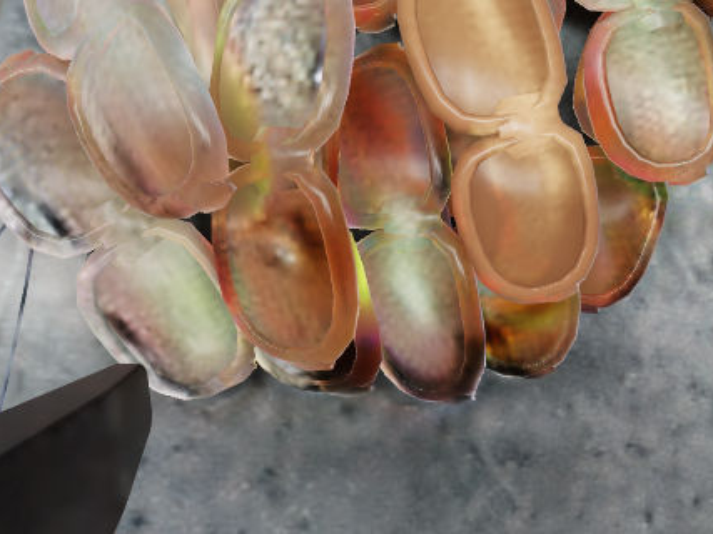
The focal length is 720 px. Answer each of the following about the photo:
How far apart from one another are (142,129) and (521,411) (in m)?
0.149

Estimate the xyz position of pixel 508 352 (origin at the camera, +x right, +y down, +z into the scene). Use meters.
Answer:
(0.047, 0.027, 0.225)

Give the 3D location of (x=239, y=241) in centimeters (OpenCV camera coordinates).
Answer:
(-3.0, -0.7, 18.8)

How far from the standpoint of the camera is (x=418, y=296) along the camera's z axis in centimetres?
20.7

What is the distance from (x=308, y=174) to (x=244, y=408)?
8.2 centimetres

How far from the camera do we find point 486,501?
0.237m

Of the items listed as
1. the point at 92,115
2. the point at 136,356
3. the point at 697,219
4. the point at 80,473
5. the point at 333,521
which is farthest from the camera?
the point at 697,219

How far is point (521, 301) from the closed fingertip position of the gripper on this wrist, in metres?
0.105

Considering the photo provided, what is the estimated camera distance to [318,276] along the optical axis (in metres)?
0.181

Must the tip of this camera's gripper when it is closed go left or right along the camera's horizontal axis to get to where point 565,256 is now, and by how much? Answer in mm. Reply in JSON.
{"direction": "right", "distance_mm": 46}

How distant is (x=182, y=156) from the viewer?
0.547ft

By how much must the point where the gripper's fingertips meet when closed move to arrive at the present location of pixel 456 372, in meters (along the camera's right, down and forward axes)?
(0.017, 0.011, 0.105)

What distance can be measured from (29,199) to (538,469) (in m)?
0.177

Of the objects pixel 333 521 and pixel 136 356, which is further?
pixel 333 521

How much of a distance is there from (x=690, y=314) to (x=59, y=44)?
0.218 m

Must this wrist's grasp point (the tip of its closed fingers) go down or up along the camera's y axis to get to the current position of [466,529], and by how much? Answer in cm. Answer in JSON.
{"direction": "down", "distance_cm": 6.6}

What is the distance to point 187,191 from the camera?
168mm

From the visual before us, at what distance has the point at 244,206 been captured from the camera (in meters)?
0.184

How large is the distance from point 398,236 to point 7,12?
4.90 inches

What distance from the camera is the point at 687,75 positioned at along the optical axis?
0.675 feet

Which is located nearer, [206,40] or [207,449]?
[206,40]

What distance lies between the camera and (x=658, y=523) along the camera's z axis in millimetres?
253

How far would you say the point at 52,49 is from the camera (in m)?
0.184

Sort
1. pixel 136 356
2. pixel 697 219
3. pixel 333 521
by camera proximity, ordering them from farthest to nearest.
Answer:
1. pixel 697 219
2. pixel 333 521
3. pixel 136 356

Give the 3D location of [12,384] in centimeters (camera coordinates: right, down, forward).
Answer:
(-9.5, 3.3, 20.3)

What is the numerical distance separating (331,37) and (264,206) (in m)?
0.044
